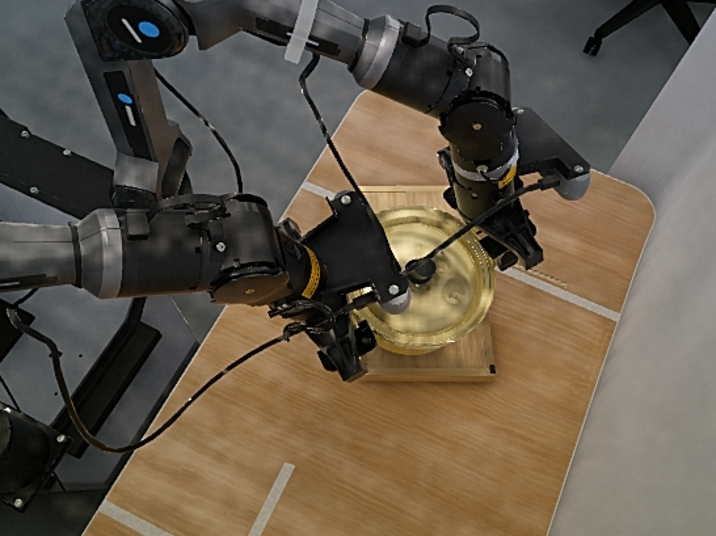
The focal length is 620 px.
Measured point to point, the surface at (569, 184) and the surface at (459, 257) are 0.151 m apart.
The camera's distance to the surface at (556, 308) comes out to 0.772 m.
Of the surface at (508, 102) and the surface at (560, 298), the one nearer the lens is the surface at (508, 102).
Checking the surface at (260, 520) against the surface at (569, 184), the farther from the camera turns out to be the surface at (260, 520).
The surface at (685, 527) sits 0.383 m from the camera.
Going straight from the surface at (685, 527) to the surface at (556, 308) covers 0.407 m.
